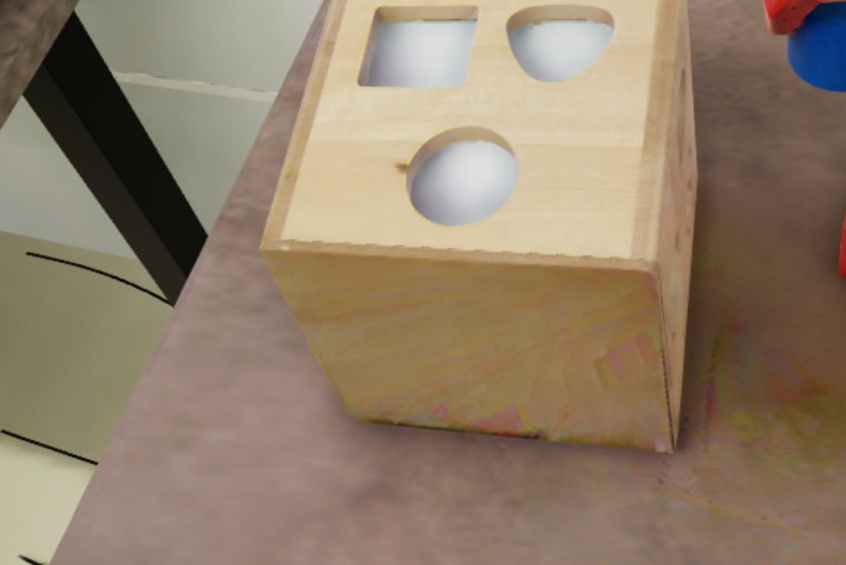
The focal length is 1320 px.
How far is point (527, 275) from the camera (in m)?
0.44
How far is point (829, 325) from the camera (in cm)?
54.9
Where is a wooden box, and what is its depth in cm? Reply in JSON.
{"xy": [512, 134], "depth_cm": 47.1}
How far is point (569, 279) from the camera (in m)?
0.44
